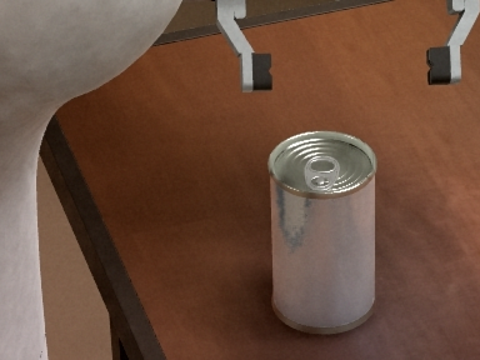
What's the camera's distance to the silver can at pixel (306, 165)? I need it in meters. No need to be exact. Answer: 1.3 m
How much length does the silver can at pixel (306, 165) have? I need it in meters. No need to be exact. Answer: 0.1 m
